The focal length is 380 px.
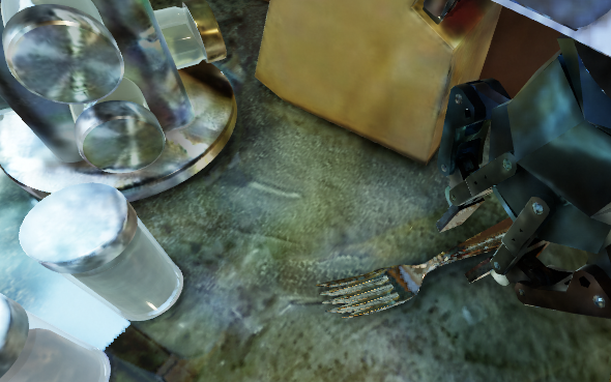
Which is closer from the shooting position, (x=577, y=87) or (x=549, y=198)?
(x=577, y=87)

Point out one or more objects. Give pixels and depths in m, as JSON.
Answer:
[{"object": "fork", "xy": [406, 285], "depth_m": 0.244}]

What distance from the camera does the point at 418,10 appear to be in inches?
8.84

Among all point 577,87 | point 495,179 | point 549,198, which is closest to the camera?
point 577,87

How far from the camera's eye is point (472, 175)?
7.69 inches

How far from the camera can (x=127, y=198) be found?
30.7 centimetres

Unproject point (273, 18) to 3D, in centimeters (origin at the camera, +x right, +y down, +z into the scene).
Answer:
(-1.8, -13.1, 30.3)

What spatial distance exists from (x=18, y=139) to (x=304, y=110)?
22.0 centimetres

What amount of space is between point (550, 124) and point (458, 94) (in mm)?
79

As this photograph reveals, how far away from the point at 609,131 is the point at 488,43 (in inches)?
9.07

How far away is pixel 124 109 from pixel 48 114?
6.3 centimetres

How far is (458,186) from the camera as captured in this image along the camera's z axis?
8.55 inches

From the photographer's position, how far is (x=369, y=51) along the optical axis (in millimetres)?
267

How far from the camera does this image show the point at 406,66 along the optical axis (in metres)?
0.255

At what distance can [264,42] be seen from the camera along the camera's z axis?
1.082 feet

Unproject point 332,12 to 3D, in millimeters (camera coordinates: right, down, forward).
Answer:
(23, -121, 264)

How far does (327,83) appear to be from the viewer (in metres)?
0.317
